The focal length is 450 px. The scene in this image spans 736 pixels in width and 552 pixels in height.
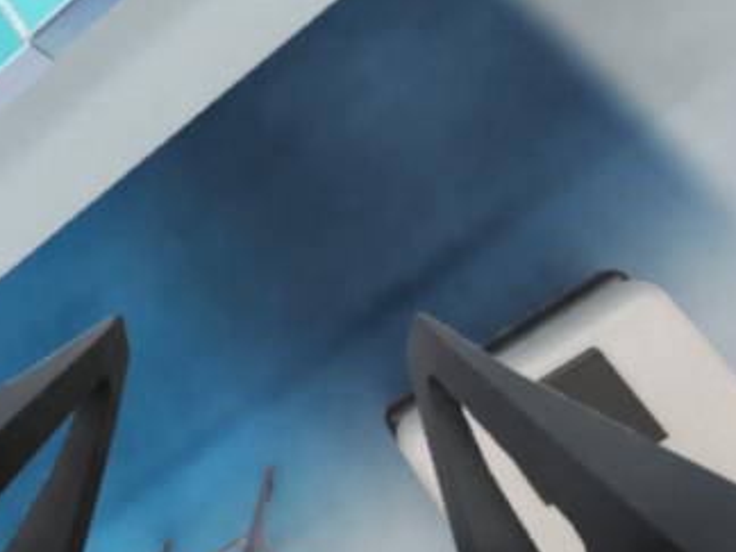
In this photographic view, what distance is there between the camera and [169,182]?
3.015 ft

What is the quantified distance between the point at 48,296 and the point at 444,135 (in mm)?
960

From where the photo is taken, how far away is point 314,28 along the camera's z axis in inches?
36.42

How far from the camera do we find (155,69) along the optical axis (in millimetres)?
667

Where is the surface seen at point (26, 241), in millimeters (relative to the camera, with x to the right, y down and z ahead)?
(-774, -72, 843)

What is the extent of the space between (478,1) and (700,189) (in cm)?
54.6

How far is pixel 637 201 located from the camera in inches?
39.08

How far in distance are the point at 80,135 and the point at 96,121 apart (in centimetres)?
3.9

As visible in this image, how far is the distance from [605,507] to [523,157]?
38.66 inches

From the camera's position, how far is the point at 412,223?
0.964 m

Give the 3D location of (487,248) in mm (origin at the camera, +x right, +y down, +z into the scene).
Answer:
(208, -68, 978)

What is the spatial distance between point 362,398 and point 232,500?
0.349 meters

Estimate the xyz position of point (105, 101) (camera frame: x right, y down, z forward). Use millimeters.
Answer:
(-449, -298, 640)

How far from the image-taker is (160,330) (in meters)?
0.937

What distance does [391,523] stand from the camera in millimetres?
994

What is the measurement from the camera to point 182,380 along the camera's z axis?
0.947m

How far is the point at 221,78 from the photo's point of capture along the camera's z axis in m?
0.854
